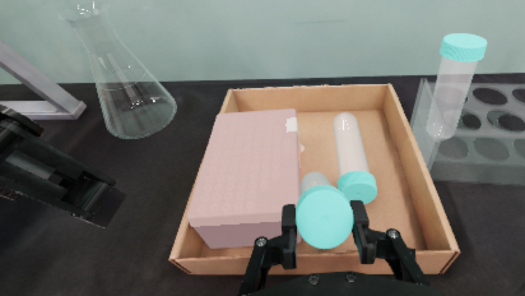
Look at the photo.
end effector to the pink pipette tip box at (x=240, y=156) axial: 7.3 centimeters.
the pink pipette tip box at (x=240, y=156) left/right of gripper: Left.
distance, fingertips to the large test tube at (x=459, y=77): 17.4 centimeters.
tool tip to the clear conical flask at (x=138, y=106) along axis: 17.1 centimeters.
required vertical end effector shift to the clear conical flask at (x=138, y=106), wrist frame: Up: 1.4 centimeters.
fingers-to-pink pipette tip box at (x=240, y=156) vertical offset, tool frame: Up: 0.2 centimeters.
